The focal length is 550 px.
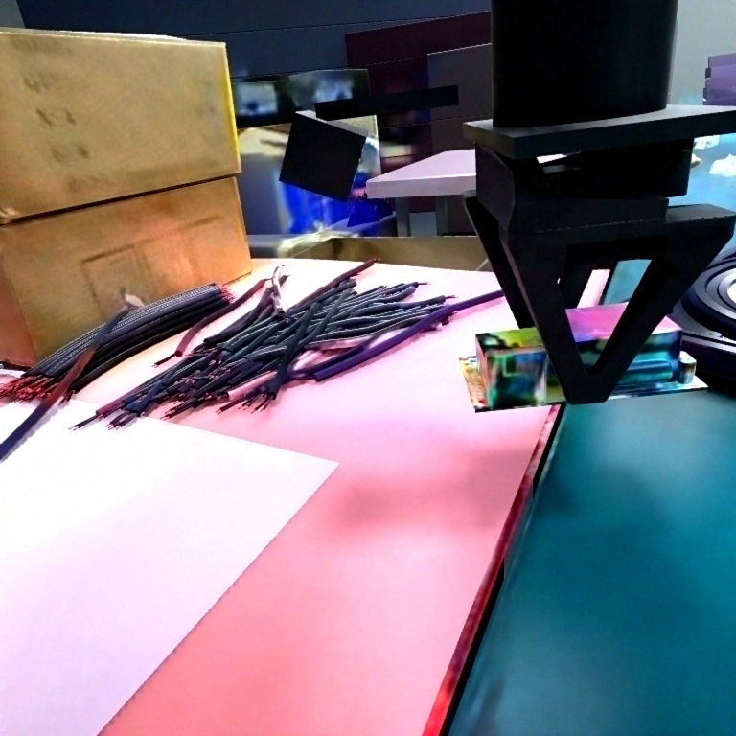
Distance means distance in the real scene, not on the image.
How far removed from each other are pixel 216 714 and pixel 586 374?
177mm

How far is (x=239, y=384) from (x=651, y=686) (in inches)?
11.82

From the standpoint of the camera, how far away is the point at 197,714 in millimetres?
187

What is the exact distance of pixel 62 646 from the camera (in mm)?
218

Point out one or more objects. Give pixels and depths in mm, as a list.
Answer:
- single loose wire (21, 433): 369 mm
- black wire (305, 323): 446 mm

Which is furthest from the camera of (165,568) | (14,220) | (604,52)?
(14,220)

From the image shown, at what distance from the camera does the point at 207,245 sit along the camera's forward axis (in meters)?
0.623

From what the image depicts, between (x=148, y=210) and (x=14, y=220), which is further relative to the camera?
(x=148, y=210)

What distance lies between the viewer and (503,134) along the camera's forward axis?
161 mm

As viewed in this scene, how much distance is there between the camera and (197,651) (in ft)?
0.689

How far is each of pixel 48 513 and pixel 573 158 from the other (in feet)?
1.050

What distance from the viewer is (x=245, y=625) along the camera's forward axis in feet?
0.715

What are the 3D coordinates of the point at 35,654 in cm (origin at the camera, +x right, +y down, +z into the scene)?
(-13.2, 11.3, 21.6)

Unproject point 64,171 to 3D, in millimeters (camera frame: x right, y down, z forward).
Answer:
(-256, -166, 461)

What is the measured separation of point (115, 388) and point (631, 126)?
404 mm

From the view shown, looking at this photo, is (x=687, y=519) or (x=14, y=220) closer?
(x=687, y=519)

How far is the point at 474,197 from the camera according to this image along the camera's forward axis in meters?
0.232

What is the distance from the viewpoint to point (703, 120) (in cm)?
14.6
